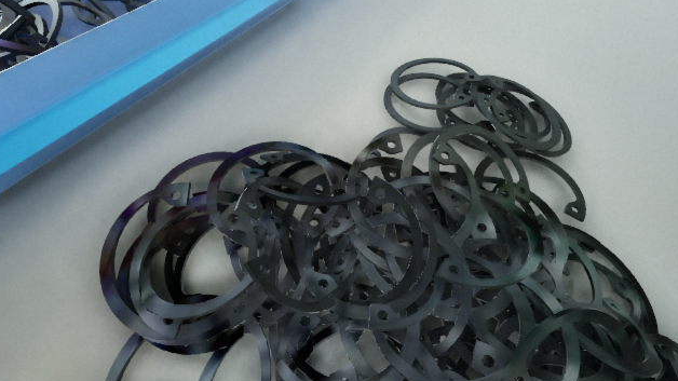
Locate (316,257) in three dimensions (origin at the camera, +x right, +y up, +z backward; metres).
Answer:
(-0.006, -0.018, -0.080)

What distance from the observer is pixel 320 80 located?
123 mm

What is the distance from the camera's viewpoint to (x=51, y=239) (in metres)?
0.078

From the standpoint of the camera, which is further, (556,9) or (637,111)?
(556,9)

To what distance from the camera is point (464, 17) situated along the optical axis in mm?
164

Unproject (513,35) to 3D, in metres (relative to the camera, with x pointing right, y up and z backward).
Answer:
(0.093, 0.083, -0.160)

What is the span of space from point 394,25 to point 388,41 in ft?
0.051

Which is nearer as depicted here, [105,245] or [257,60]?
[105,245]

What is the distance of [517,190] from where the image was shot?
0.090 meters

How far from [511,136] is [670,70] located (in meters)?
0.137

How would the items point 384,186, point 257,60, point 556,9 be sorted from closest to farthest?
point 384,186
point 257,60
point 556,9

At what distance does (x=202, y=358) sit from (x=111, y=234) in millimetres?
35

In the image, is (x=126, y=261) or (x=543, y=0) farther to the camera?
(x=543, y=0)

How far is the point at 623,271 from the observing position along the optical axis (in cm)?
8.9

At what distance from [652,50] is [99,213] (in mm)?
270

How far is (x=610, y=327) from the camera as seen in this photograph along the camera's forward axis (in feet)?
0.197

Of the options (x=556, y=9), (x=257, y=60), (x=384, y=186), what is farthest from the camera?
(x=556, y=9)

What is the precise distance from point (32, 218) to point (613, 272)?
0.542ft

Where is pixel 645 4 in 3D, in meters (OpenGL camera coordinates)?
(0.203, 0.123, -0.199)

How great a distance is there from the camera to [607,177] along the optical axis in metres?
0.112

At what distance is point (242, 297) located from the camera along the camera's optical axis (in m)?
0.066

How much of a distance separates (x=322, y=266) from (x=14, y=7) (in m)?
0.109

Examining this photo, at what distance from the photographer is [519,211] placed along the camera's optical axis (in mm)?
80
